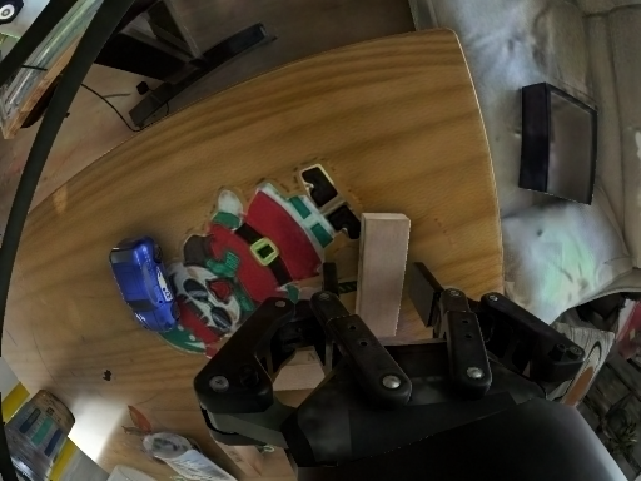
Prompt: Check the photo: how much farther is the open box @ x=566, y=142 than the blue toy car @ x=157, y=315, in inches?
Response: 16.1 inches

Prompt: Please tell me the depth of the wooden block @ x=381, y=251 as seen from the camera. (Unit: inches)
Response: 6.1 inches

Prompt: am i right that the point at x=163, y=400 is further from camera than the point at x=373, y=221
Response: yes

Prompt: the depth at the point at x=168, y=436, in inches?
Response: 9.3 inches

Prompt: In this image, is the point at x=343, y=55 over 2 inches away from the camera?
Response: yes

